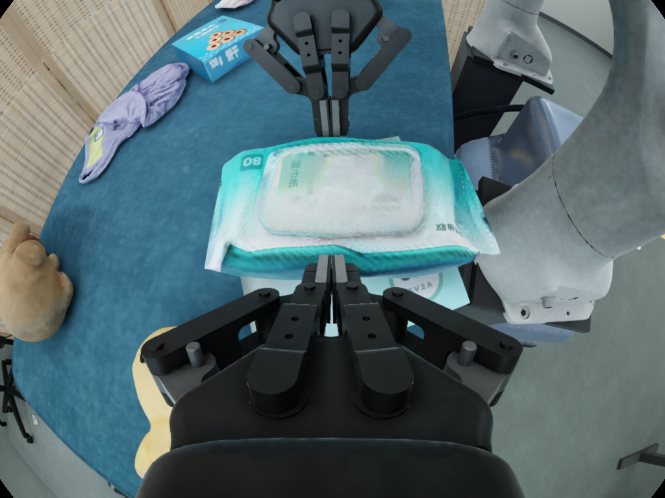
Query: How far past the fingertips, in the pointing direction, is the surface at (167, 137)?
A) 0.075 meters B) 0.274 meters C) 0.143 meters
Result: B)
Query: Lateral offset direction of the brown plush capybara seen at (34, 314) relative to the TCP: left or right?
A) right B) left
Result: B)
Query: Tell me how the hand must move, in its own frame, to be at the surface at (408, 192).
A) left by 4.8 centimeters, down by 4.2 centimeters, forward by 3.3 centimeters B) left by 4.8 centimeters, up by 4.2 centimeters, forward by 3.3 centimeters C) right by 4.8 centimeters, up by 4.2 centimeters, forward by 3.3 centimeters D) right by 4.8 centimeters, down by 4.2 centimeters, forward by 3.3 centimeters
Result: C)
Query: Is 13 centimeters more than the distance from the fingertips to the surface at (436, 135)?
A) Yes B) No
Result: B)
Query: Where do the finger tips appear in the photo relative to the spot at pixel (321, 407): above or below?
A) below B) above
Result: B)
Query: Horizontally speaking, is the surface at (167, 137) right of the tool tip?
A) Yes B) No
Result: B)
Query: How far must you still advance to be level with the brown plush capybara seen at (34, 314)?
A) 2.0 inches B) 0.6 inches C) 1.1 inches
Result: C)
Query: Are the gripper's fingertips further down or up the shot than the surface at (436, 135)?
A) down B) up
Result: A)
